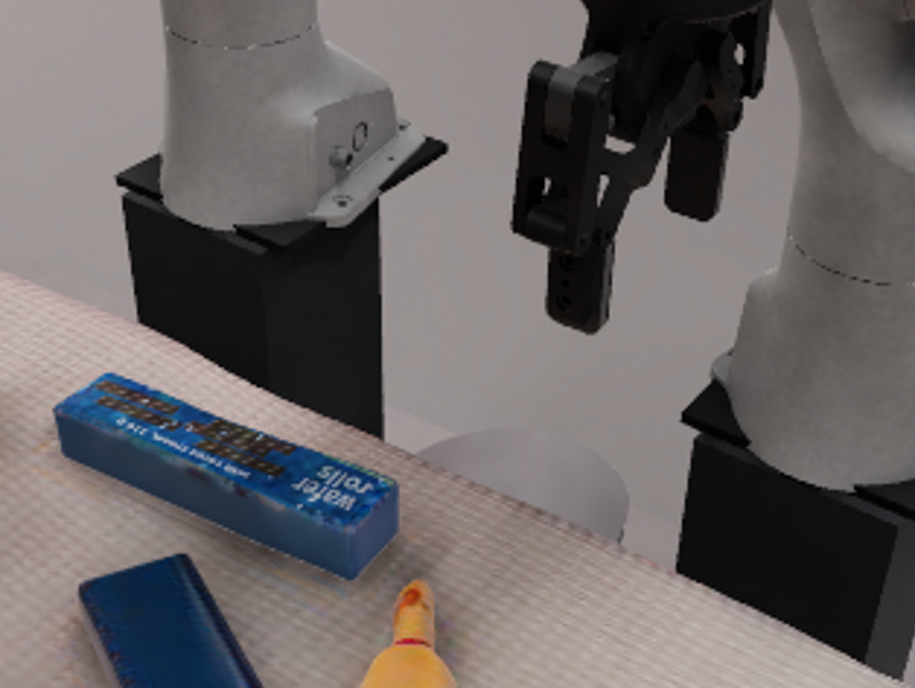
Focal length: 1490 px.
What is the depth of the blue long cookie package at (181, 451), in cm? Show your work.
Actual span ≈ 21.3 cm
Edges: (61, 402), (392, 539)
Apparent span = sqrt((392 - 61)^2 + (539 - 402)^2) = 358 px
Depth = focal length * actual span / apparent span = 1490 * 21.3 / 358 = 88.7 cm
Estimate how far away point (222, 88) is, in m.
1.054
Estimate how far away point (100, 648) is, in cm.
74.1
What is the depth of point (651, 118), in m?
0.490
